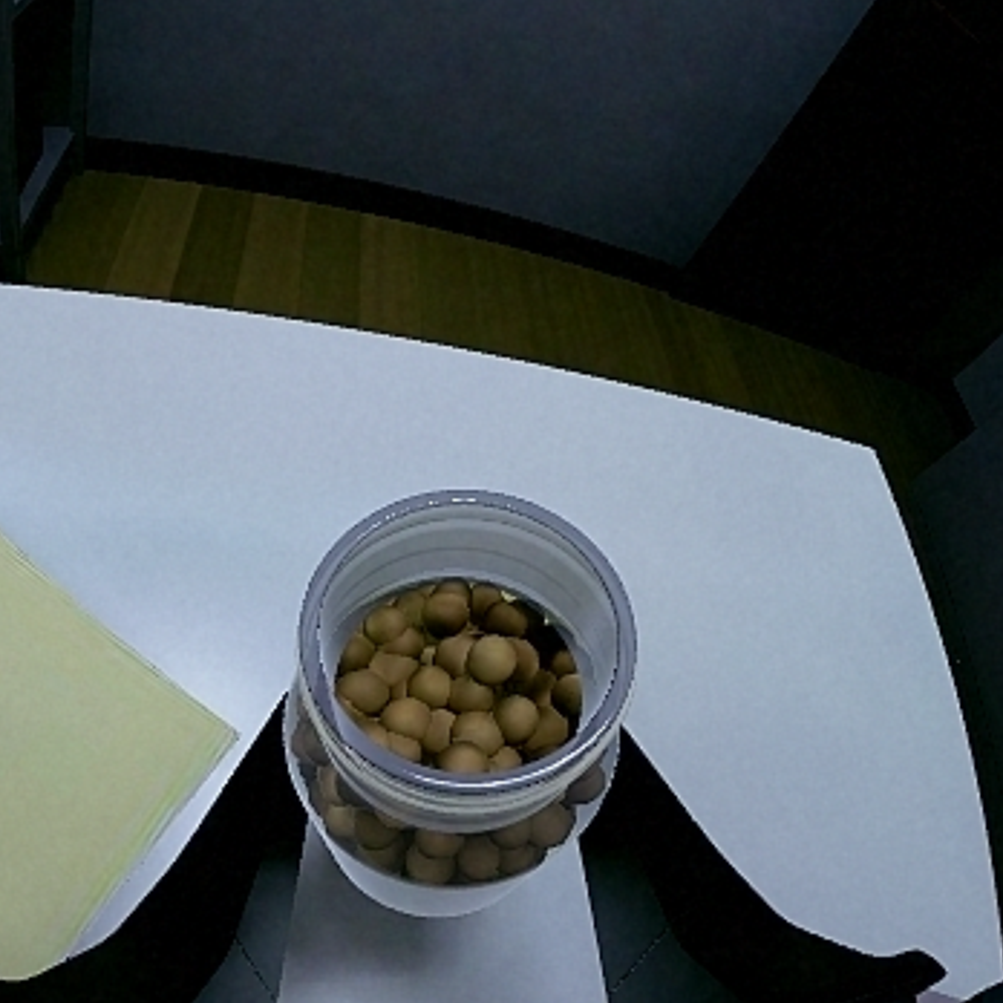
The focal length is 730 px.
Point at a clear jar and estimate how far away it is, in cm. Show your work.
Pixel: (413, 831)
Opposite edges: (297, 664), (619, 744)
Size in pixels = sqrt((619 - 297)**2 + (744 - 664)**2) = 332 px
Real size ~ 3.3 cm
Distance = focal length * real size / size in pixels = 730 * 3.3 / 332 = 7.3 cm
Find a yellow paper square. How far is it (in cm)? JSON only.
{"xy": [30, 799], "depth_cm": 17.0}
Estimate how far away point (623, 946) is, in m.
0.10
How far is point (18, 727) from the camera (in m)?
0.18
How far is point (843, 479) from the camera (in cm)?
35.4
